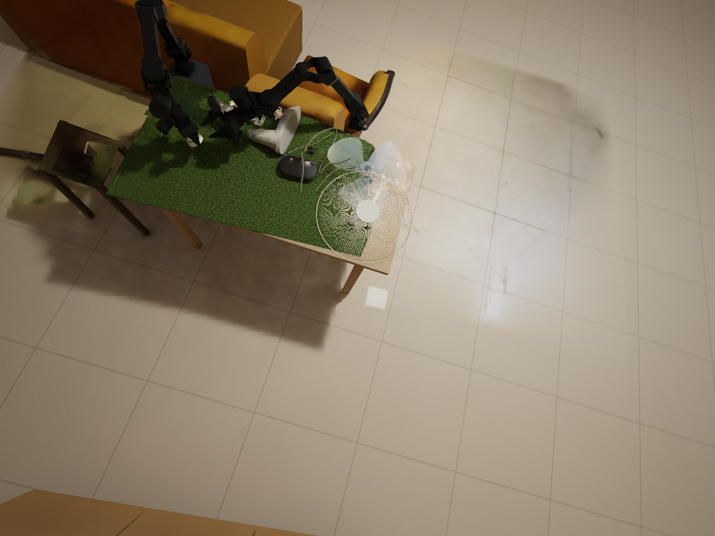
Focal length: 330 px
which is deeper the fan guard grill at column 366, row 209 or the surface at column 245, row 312 surface at column 245, row 312
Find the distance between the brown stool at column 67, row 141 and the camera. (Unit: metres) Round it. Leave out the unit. 1.6
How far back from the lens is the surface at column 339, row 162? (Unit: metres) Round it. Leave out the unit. 1.4
